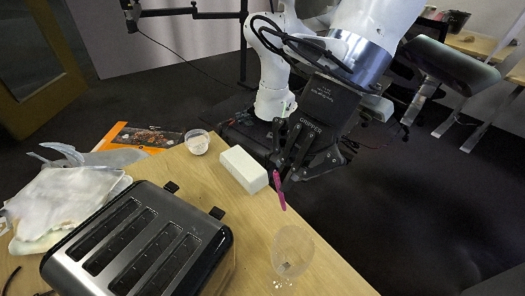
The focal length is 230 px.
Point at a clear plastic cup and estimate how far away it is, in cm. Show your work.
Location: (198, 138)
Edge pixels: (197, 128), (197, 154)
Apparent size = 154 - 128 = 26 px
Real size ≈ 10.1 cm
Depth = focal length · real size / apparent size = 230 · 10.1 / 26 = 89.3 cm
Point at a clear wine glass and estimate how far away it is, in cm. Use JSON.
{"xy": [288, 240], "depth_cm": 49.1}
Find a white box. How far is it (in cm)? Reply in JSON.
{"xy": [252, 176], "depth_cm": 72.9}
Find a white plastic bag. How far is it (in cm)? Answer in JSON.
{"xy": [49, 203], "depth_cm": 57.2}
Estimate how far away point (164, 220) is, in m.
0.458
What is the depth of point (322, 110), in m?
0.286
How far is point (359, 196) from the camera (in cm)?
169.9
